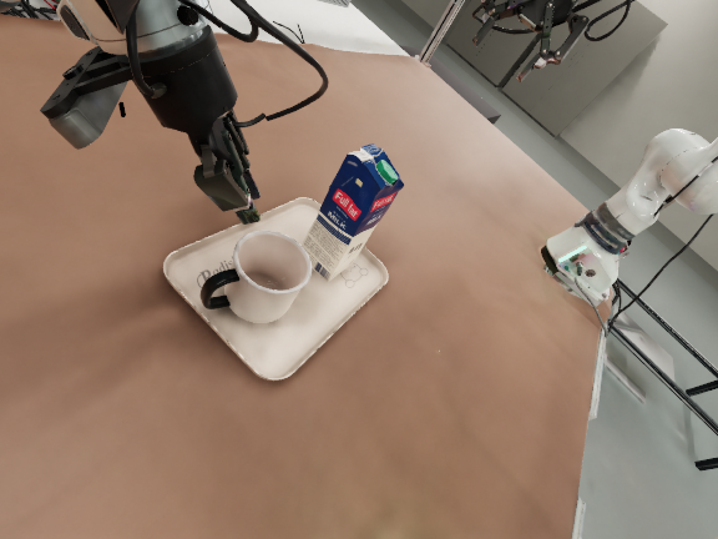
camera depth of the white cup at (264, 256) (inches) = 18.9
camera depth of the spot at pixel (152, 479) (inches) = 12.8
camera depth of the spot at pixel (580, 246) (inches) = 35.9
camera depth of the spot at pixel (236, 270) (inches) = 15.9
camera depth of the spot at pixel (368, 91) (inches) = 44.7
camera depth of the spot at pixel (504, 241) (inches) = 37.5
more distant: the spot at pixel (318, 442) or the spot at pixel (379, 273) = spot at pixel (379, 273)
